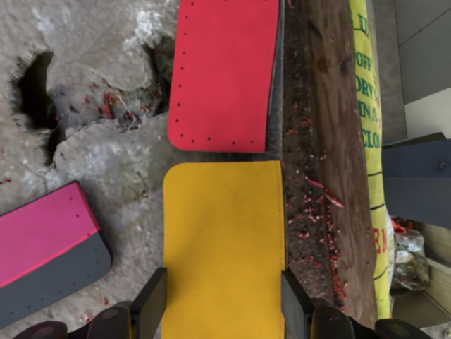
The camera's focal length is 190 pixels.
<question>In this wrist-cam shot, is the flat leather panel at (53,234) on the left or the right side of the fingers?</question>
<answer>Left.</answer>
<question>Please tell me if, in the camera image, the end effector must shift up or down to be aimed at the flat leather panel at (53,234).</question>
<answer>Up.</answer>
